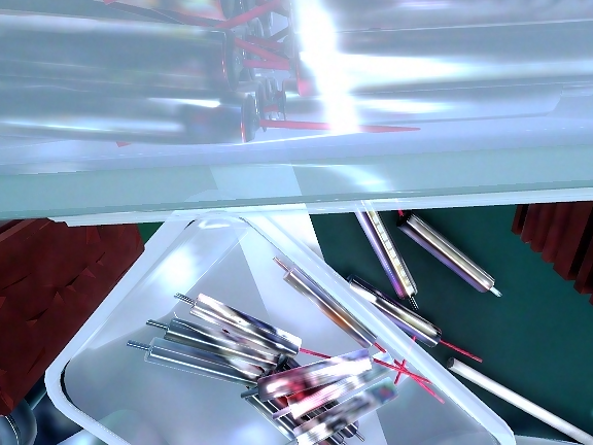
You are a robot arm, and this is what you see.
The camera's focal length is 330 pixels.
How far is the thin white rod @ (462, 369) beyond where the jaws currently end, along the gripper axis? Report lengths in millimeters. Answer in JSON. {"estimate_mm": 56}
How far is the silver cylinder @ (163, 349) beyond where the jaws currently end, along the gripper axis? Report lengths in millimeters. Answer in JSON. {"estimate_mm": 43}
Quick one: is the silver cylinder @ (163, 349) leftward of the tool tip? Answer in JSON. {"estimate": true}
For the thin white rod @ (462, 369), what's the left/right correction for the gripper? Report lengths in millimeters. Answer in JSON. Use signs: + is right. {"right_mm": 81}
